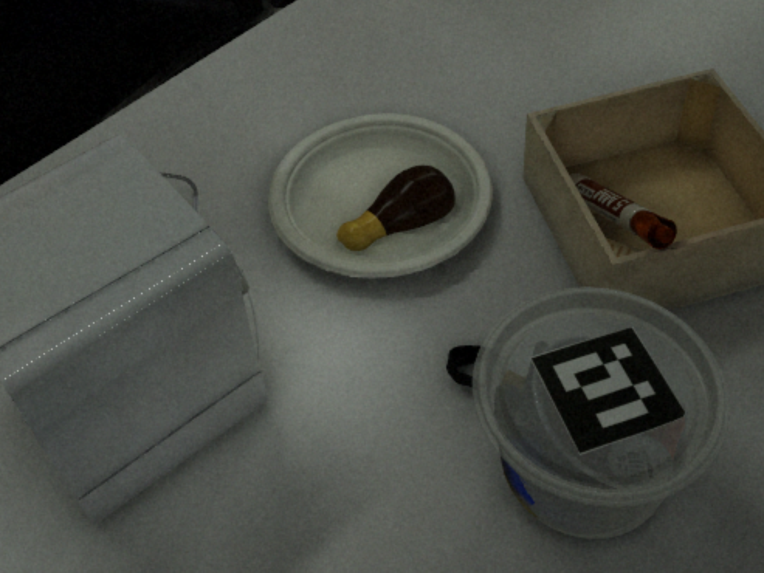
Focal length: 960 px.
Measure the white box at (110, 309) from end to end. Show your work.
Physical size: about 17.0 cm
Endpoints: (24, 184), (203, 445)
Apparent size = sqrt((203 - 24)^2 + (445 - 184)^2) = 316 px
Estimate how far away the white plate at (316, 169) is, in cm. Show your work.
Physical size: about 15.1 cm
Endpoints: (268, 195), (492, 195)
Apparent size = 492 - 268 = 224 px
Distance from the camera = focal length * physical size / apparent size = 960 * 15.1 / 224 = 64.7 cm
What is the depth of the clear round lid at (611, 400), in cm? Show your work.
Physical size: about 11.9 cm
Endpoints: (477, 355), (725, 438)
Apparent size = sqrt((725 - 477)^2 + (438 - 355)^2) = 262 px
Distance from the camera = focal length * physical size / apparent size = 960 * 11.9 / 262 = 43.6 cm
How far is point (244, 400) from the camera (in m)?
0.535
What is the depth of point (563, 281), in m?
0.601
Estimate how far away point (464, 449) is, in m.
0.527
